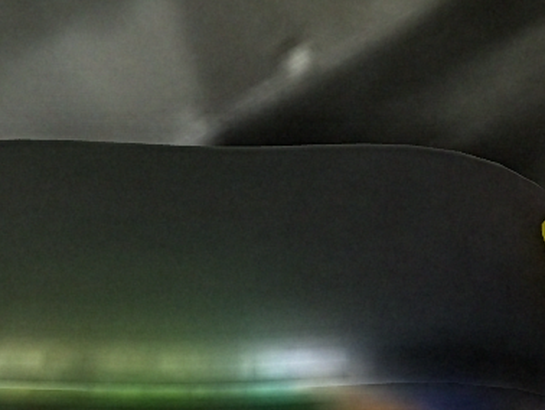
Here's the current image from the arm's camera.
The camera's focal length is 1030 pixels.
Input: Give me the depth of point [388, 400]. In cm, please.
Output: 7.6 cm
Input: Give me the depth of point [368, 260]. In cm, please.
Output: 8.5 cm
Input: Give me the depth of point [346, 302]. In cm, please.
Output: 8.1 cm
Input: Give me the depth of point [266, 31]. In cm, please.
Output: 11.5 cm
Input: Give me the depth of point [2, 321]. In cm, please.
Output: 8.1 cm
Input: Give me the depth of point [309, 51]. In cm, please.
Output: 11.6 cm
